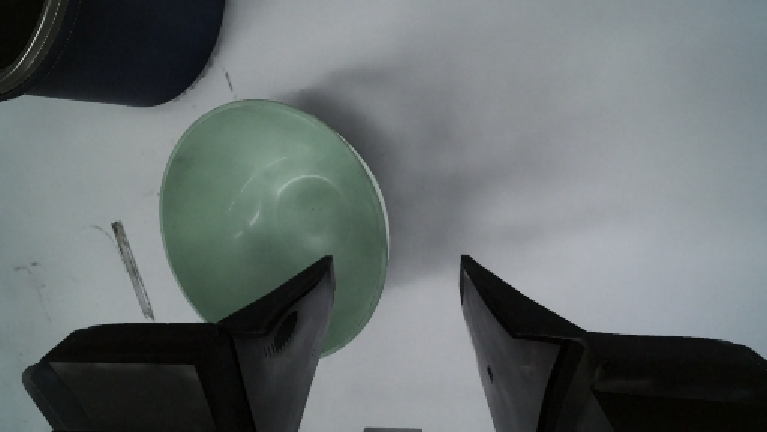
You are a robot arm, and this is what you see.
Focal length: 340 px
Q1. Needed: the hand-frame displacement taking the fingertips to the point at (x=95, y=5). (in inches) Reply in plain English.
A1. 5.5in to the left, 3.8in up and 2.4in forward.

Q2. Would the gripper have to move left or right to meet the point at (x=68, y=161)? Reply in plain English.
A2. The point at (x=68, y=161)? left.

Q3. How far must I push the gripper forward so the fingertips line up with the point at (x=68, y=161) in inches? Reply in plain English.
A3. I'd say 6.3in.

